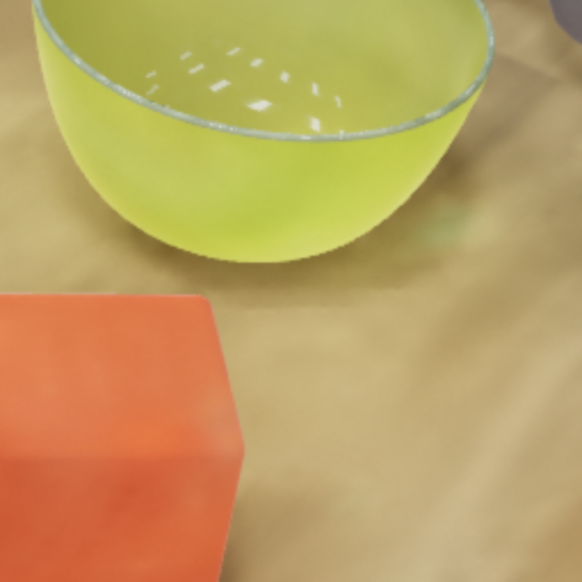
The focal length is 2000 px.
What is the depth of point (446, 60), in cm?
53.7
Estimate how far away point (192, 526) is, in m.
0.415
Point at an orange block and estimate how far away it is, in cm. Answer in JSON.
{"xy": [87, 478], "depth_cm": 40.1}
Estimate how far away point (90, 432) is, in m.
0.398
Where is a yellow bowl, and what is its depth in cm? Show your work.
Position in the image: (179, 46)
Endpoints: (43, 75), (487, 75)
Apparent span = 487 - 43 = 444 px
Physical span ≈ 11.6 cm
Depth = focal length * physical span / apparent span = 2000 * 11.6 / 444 = 52.3 cm
